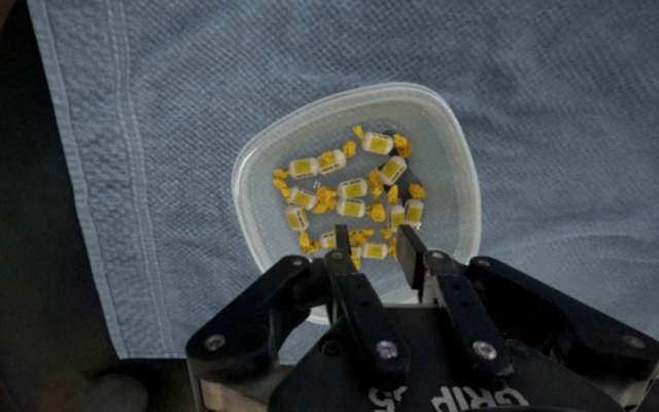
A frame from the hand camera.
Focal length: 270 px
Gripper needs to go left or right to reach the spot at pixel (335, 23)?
left
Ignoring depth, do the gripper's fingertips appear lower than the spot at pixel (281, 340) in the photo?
no
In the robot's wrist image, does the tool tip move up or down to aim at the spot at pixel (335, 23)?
up
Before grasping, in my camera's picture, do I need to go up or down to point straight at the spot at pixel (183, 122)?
up
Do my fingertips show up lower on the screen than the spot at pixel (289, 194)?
yes
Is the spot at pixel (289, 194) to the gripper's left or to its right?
left
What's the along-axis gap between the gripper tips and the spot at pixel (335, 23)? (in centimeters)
8.7
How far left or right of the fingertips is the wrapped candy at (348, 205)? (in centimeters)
left 0.7
